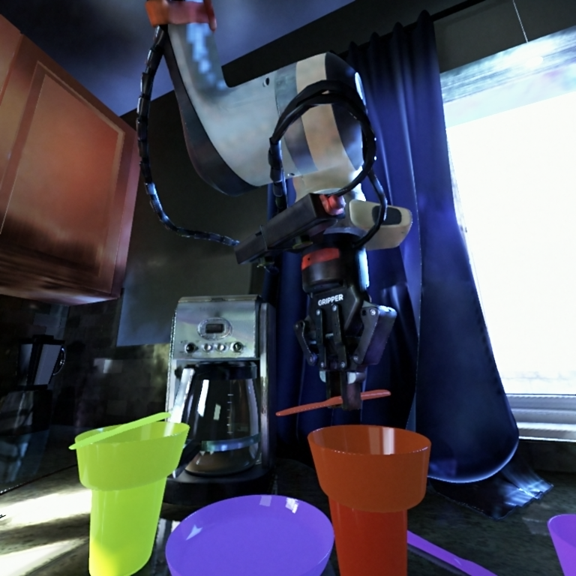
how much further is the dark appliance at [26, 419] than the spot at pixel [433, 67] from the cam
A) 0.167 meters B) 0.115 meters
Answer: A)
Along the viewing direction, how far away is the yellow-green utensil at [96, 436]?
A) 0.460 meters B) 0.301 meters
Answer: B)
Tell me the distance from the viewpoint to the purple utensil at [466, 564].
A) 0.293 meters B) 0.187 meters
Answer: A)
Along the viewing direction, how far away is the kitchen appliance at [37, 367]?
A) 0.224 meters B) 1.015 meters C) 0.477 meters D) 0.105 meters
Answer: B)
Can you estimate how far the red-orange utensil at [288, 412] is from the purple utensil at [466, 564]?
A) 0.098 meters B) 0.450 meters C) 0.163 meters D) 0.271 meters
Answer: D)
